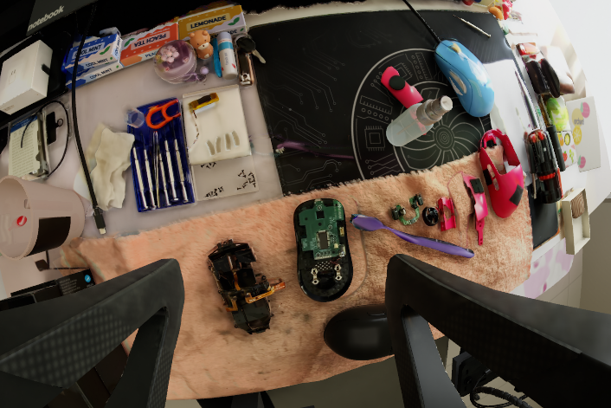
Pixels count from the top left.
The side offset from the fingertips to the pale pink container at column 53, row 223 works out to 237 mm left.
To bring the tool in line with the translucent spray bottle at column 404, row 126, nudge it right.
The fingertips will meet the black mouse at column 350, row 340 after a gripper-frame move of 71 mm right, 189 mm down and 118 mm forward.
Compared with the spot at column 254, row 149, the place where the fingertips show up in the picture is lower.
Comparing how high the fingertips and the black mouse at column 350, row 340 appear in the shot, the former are higher.
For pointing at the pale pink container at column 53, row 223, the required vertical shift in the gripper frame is down.
